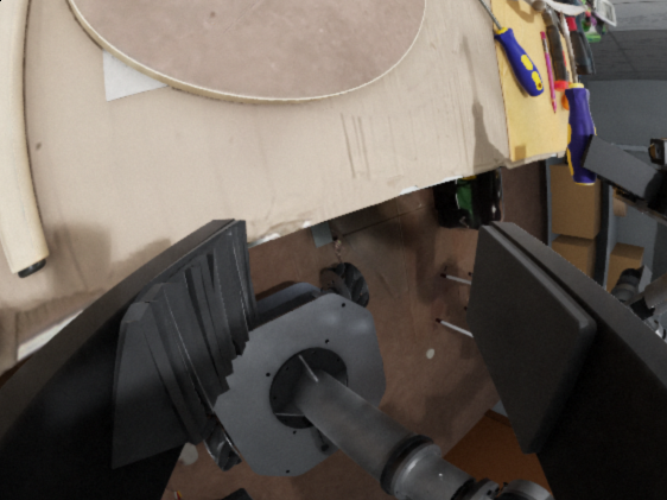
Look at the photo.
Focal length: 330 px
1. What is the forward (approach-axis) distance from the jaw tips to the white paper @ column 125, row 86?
Approximately 8 cm.
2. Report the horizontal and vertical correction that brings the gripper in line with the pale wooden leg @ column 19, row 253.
15 cm left / 1 cm up.
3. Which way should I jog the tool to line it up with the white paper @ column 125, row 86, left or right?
Left.
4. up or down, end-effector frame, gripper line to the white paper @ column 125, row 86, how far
8 cm up.
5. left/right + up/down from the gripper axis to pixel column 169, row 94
11 cm left / 7 cm up.
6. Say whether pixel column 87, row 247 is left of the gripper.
Yep.
